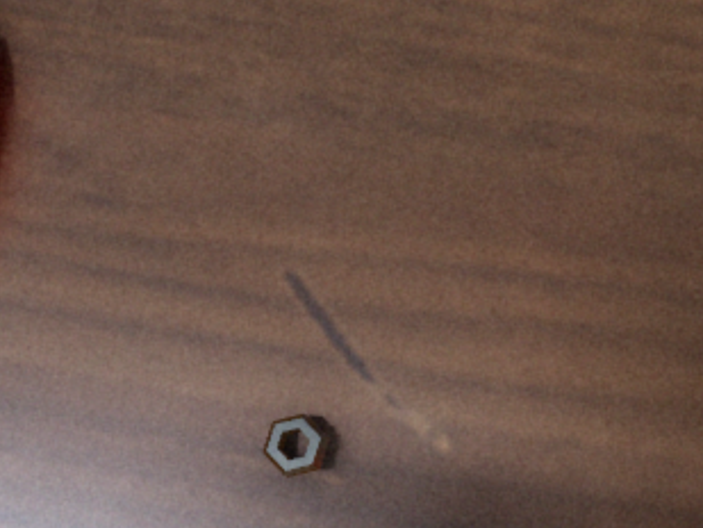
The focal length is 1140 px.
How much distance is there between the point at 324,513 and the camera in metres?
0.18

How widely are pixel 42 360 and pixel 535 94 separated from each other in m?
0.09

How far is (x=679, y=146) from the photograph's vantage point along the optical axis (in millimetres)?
183

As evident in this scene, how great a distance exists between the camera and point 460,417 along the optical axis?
0.18 meters

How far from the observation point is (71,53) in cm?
20.2

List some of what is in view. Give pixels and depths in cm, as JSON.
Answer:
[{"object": "hex nut", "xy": [276, 451], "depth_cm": 17.5}]

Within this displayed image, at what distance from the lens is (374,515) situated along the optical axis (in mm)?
176

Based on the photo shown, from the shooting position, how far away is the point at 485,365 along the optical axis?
17.9 cm

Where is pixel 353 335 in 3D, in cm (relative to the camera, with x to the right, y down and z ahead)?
(0.1, 1.1, 18.3)

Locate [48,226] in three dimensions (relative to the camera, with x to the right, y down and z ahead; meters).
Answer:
(-0.047, -0.005, 0.195)

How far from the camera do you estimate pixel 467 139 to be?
0.19 meters

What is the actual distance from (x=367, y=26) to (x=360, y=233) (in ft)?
0.12

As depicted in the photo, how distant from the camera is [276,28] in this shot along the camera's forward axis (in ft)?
0.65

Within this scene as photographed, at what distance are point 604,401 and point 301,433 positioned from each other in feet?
0.16

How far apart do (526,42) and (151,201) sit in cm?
6.6
